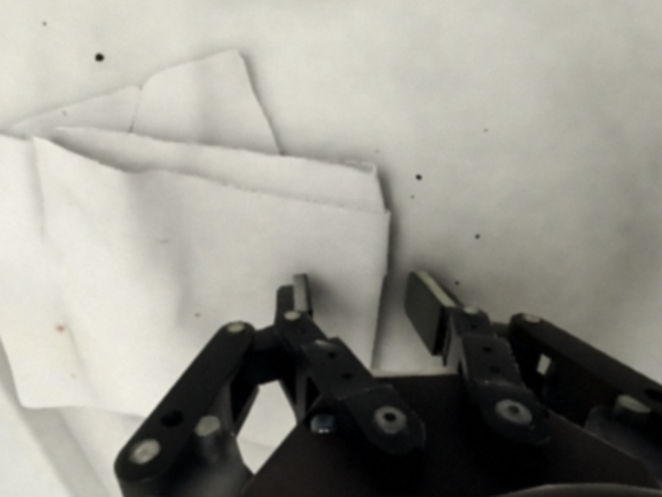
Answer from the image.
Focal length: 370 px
Does the point at (29, 23) appear deeper in the image than the point at (407, 462)? Yes or no?
yes
So how far away from us is the point at (351, 196) in this picture? Tell me briefly.
It's 151 mm away.
What's the camera depth reading for the point at (157, 330)? Tell me briefly.
The camera is 171 mm from the point at (157, 330).
